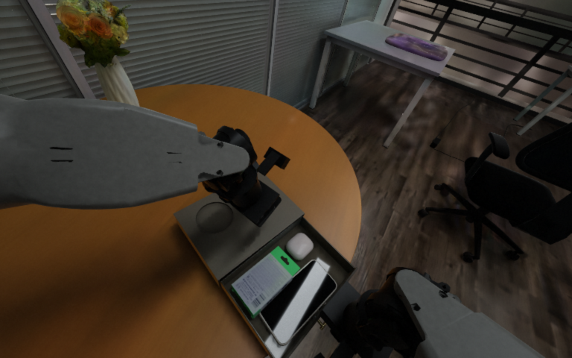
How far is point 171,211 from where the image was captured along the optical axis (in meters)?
0.525

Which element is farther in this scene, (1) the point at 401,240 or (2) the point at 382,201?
(2) the point at 382,201

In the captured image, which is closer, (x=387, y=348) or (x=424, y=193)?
(x=387, y=348)

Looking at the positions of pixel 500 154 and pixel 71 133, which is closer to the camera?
pixel 71 133

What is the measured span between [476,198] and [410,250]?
1.614 feet

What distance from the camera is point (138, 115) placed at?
18.0cm

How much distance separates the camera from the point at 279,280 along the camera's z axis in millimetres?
427

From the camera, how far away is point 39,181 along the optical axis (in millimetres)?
155

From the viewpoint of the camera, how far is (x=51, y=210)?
481 mm

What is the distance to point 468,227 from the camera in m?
1.618

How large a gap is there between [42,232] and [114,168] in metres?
0.480

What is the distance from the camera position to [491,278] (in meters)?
1.362

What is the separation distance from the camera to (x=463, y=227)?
1610mm

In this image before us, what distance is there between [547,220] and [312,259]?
139.7cm

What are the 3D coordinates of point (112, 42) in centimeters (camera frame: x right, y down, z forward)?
(-42.2, -33.3, 51.4)

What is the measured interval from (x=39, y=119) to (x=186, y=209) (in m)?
0.346

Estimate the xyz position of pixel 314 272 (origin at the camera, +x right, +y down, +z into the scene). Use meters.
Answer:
(0.063, 0.206, 0.466)
